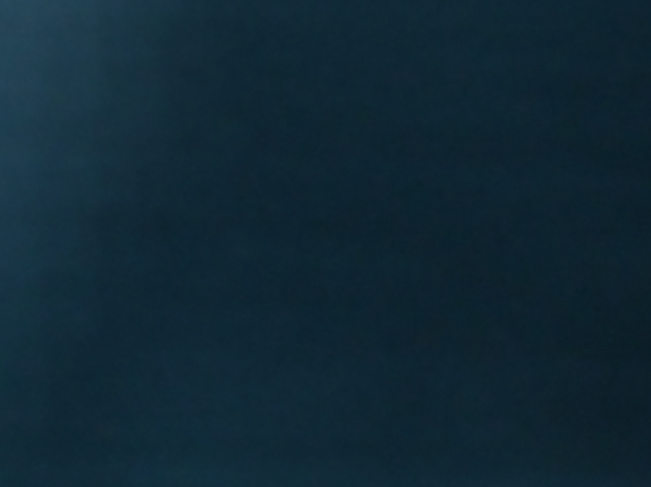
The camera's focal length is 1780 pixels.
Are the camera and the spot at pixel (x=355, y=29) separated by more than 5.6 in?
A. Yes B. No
B.
